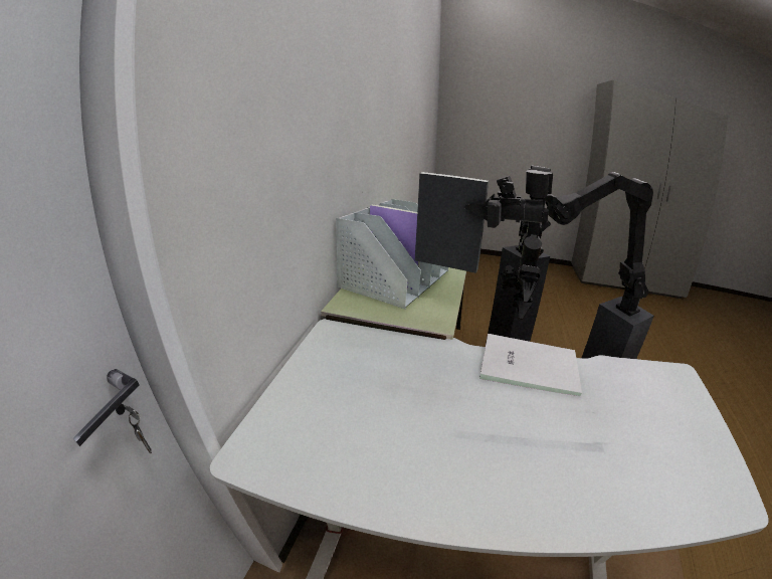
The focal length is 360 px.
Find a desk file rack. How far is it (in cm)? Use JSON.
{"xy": [362, 225], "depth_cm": 104.5}
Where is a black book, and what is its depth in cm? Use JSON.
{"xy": [437, 209], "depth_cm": 95.0}
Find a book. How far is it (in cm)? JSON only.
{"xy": [508, 367], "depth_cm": 83.4}
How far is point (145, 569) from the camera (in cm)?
48.3
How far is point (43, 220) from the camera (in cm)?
32.0
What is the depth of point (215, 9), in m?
0.42
